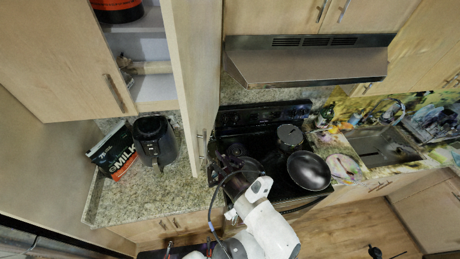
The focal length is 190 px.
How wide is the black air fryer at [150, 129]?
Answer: Around 27 cm
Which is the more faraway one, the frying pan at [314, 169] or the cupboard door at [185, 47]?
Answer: The frying pan
